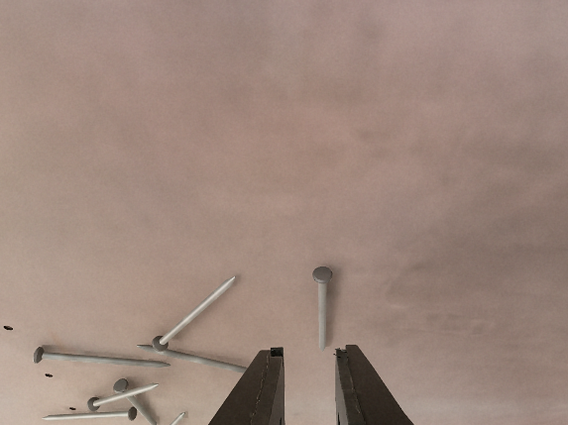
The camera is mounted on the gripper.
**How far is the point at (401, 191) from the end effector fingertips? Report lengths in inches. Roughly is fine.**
about 2 inches

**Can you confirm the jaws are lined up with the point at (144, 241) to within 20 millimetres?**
no

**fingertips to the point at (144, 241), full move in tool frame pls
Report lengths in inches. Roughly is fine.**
1 inch left, 1 inch up and 1 inch forward

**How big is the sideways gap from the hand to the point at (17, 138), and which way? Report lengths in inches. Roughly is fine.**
2 inches left

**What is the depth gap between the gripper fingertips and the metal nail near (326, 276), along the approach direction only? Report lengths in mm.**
about 13 millimetres

